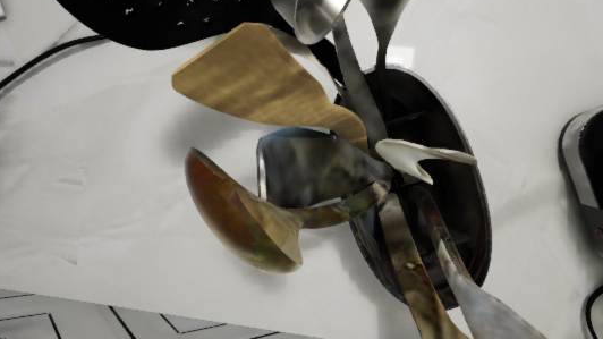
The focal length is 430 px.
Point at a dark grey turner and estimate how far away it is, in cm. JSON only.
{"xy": [311, 177], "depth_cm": 31.6}
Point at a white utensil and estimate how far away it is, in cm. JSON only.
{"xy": [406, 164], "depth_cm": 32.4}
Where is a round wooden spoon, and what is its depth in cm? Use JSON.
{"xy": [254, 243], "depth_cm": 18.1}
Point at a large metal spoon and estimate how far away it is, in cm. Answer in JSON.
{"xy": [382, 6], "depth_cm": 28.5}
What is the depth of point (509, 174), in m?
0.47
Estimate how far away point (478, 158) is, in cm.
47.1
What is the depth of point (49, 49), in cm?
52.0
